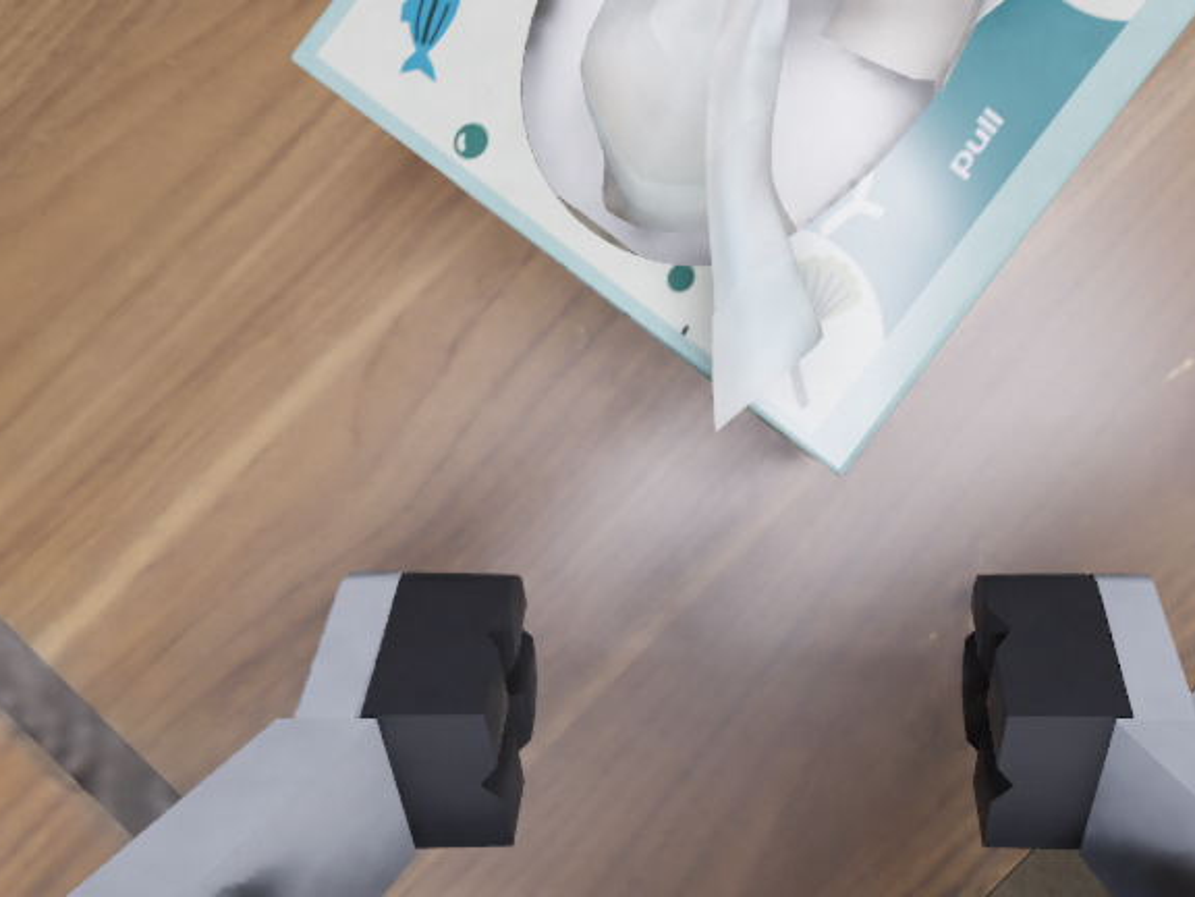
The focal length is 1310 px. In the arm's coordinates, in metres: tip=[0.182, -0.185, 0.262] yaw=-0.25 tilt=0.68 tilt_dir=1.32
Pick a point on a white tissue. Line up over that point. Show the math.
White tissue: pixel (658, 73)
Spot straight below the gripper: (753, 483)
Offset right in the picture ≈ -0.012 m
Offset up in the picture ≈ 0.063 m
Picture right, in the arm's axes = (cos(yaw), sin(yaw)) = (cos(-0.25), sin(-0.25)) = (0.969, -0.247)
Picture up, in the arm's axes = (-sin(yaw), cos(yaw)) = (0.247, 0.969)
Move = offset right · picture right + offset up · picture up = -0.012 · (0.969, -0.247) + 0.063 · (0.247, 0.969) = (0.004, 0.064) m
Goal = tip + move = (0.182, -0.185) + (0.004, 0.064) = (0.186, -0.121) m
Distance to move = √(0.004² + 0.064²) = 0.064 m
Already lined up (within 0.02 m)? 0.064 ≥ 0.02, so no
